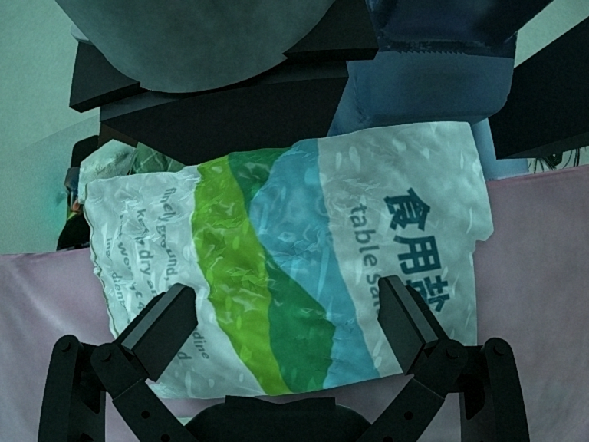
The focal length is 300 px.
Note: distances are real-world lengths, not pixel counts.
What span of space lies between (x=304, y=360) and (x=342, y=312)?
0.03m

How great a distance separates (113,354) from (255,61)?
132mm

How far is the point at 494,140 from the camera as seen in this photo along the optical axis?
0.47m

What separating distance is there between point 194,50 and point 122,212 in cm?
8.2

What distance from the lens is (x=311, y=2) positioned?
0.11 metres

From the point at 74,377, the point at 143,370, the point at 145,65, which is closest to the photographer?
the point at 74,377

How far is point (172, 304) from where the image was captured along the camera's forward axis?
0.333 ft

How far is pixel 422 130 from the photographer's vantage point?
130 millimetres

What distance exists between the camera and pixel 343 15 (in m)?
0.13

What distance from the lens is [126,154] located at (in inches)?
20.71

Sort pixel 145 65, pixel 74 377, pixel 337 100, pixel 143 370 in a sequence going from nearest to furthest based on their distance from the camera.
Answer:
1. pixel 74 377
2. pixel 143 370
3. pixel 145 65
4. pixel 337 100

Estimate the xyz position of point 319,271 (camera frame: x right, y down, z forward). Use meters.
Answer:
(0.010, 0.020, 0.118)

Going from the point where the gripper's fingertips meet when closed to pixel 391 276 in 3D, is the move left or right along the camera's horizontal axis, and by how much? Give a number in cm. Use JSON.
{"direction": "right", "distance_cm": 4.4}

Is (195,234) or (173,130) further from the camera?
(173,130)

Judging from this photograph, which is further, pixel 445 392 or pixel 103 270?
pixel 103 270

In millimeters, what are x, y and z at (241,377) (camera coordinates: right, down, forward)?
(-25, 74, 126)

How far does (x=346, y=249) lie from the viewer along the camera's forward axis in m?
0.12

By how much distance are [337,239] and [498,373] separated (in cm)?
8.0

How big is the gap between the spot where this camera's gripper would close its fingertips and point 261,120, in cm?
11.0

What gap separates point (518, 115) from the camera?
0.38 m

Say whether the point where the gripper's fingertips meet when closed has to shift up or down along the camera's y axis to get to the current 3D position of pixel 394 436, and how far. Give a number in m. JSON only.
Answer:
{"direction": "down", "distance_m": 0.028}

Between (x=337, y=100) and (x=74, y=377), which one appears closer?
(x=74, y=377)

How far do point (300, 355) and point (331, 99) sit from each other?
0.14 meters

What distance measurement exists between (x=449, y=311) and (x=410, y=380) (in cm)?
7.5

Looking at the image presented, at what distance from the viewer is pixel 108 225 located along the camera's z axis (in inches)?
5.10

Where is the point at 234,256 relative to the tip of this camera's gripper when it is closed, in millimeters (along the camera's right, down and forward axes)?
(-20, -9, -17)

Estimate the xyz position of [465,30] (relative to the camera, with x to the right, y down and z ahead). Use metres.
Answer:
(0.195, -0.217, 0.251)
